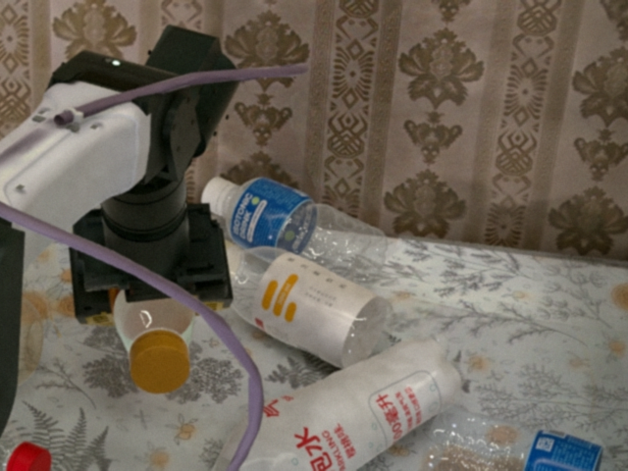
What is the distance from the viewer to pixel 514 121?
1487 mm

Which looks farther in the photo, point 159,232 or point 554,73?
point 554,73

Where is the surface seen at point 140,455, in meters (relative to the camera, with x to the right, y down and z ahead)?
(-0.126, 0.160, 1.313)

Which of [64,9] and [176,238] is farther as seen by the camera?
[64,9]

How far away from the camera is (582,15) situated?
1424 millimetres

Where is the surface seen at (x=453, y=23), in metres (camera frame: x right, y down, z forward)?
(0.111, -0.169, 1.438)

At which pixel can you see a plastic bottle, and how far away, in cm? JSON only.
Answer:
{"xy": [328, 316], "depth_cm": 136.7}

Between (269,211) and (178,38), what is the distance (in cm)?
30.5

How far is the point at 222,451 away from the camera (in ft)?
4.199

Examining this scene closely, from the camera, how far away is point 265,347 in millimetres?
1417

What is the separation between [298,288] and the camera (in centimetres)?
138.2

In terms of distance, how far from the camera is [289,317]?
4.530ft

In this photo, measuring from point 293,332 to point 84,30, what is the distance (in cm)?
30.9

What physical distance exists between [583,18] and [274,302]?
1.089 ft

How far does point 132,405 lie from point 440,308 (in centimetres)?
27.4

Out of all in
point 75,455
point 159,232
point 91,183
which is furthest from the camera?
point 75,455

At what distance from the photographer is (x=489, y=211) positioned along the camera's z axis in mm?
1545

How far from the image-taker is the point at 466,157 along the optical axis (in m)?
1.512
